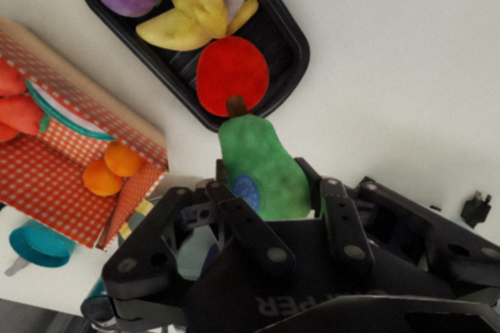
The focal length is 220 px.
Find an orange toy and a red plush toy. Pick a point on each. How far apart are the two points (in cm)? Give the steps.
Orange toy: pixel (96, 176), depth ≈ 31.7 cm
Red plush toy: pixel (216, 78), depth ≈ 21.2 cm
Difference in the image plane ≈ 20.1 cm
Depth difference = 31.7 - 21.2 = 10.5 cm
Distance = √(difference in the image plane² + depth difference²) = √(20.1² + 10.5²) = 22.7 cm
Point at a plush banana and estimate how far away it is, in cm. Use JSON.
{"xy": [175, 25], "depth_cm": 22.3}
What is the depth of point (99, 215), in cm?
33.5
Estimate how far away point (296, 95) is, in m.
0.298
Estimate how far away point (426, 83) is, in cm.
28.3
